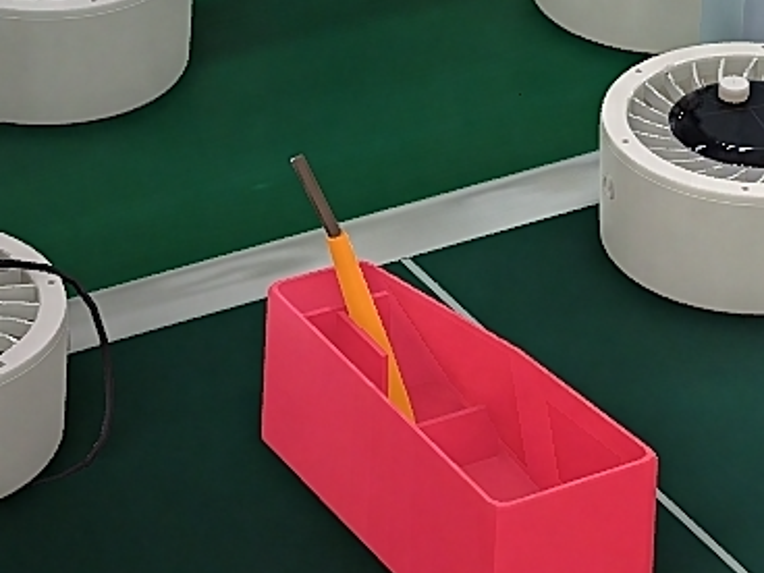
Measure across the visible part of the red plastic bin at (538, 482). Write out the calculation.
Physical span ≈ 10.4 cm
Opposite edges: (365, 543), (541, 367)
Span in the image = √((541 − 365)² + (543 − 367)²) = 249 px
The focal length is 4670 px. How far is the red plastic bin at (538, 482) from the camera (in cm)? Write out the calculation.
Distance = focal length × physical span / span in the image = 4670 × 10.4 / 249 = 195.1 cm
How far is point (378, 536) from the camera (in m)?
1.944
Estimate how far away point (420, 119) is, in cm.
227.8
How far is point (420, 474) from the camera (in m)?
1.900
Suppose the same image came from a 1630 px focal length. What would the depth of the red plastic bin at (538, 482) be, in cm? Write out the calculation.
Distance = focal length × physical span / span in the image = 1630 × 10.4 / 249 = 68.1 cm
